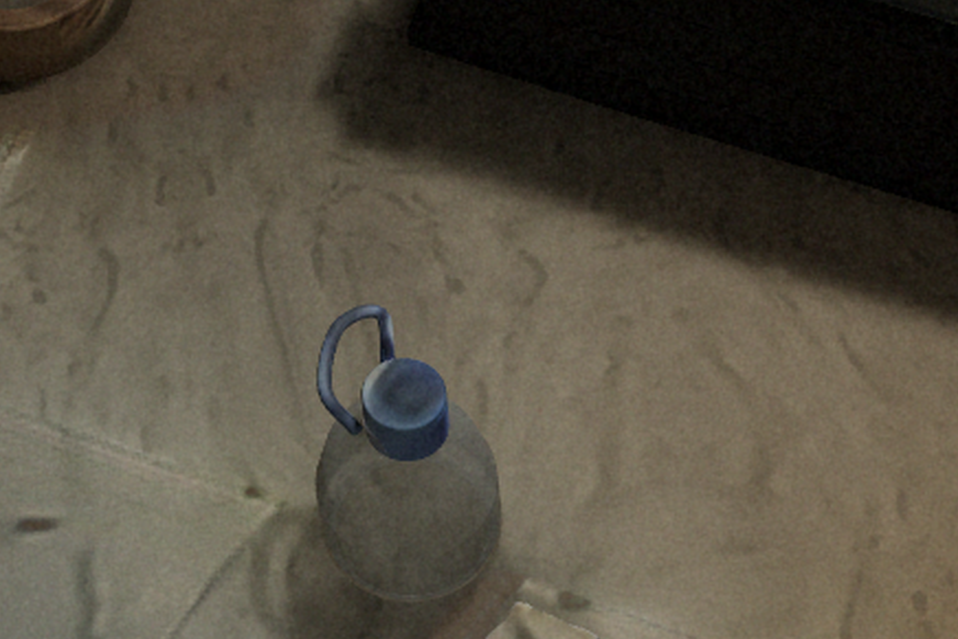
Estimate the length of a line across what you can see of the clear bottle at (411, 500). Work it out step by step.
Physical size ≈ 7.7 cm
Edges: (316, 500), (500, 500)
Size in the image = 500 - 316 = 184 px
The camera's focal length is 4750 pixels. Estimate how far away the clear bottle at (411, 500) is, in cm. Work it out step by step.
Distance = focal length * physical size / size in the image = 4750 * 7.7 / 184 = 198.8 cm
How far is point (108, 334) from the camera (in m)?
2.073
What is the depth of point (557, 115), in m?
2.123
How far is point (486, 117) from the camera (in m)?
2.123
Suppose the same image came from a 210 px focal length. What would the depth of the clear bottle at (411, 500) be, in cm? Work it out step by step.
Distance = focal length * physical size / size in the image = 210 * 7.7 / 184 = 8.8 cm
